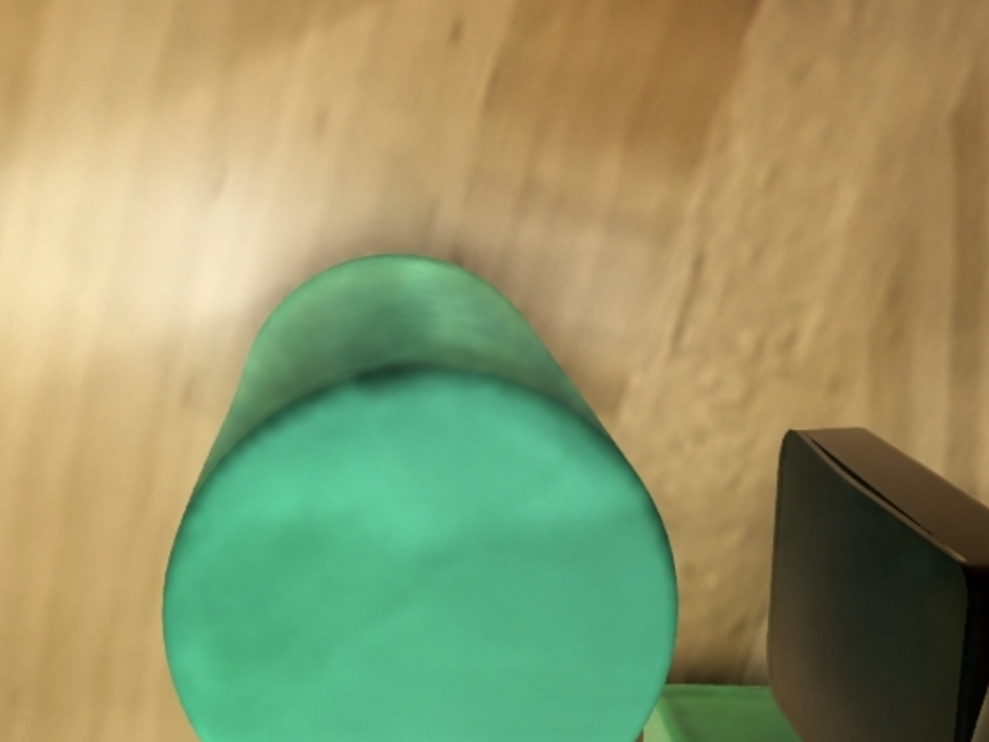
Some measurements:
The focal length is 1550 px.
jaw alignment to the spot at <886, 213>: Right 62 mm, up 20 mm
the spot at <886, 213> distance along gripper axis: 60 mm
